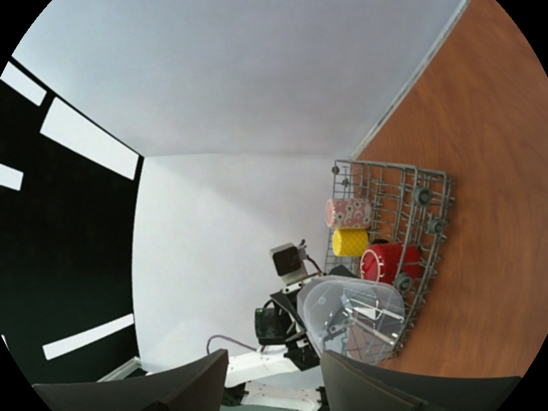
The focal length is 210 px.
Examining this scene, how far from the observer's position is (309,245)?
2.495 feet

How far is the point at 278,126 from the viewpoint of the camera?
626 millimetres

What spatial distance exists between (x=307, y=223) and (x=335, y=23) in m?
0.649

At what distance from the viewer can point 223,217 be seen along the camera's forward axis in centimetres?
78.7

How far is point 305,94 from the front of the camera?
0.464 m

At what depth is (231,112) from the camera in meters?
0.550

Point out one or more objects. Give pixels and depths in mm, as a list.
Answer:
- pink patterned cup (340,215): 527 mm
- grey wire dish rack (424,199): 202 mm

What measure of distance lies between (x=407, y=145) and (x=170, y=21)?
52.0 centimetres

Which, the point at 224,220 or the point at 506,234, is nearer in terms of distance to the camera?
the point at 506,234

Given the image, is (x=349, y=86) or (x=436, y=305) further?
(x=349, y=86)

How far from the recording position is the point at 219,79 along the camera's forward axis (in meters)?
0.412

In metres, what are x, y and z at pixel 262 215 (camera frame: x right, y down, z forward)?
(-0.042, 0.036, 0.785)

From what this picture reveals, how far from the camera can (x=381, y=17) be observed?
215 millimetres

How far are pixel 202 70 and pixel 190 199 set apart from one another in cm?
53.8

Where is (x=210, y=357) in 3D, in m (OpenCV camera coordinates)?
(-0.028, 0.066, 0.071)

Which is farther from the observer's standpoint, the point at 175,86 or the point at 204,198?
the point at 204,198

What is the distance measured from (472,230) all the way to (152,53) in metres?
0.637

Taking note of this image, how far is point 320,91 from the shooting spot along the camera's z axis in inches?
17.64
